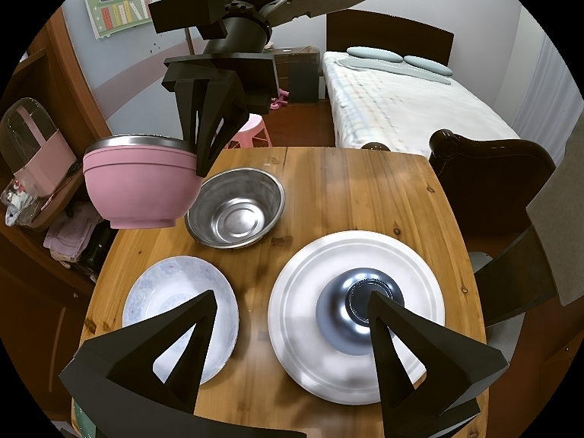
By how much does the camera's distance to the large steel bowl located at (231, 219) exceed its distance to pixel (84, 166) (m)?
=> roughly 0.238 m
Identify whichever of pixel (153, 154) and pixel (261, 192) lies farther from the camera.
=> pixel (261, 192)
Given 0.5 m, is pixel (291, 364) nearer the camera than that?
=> yes
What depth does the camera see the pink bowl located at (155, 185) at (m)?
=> roughly 0.133 m
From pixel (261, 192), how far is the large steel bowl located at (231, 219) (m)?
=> roughly 0.068 m
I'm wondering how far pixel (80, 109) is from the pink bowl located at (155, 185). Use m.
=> roughly 0.643 m
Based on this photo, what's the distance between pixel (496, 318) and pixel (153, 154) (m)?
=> roughly 0.539 m
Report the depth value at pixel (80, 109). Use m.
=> roughly 0.357 m
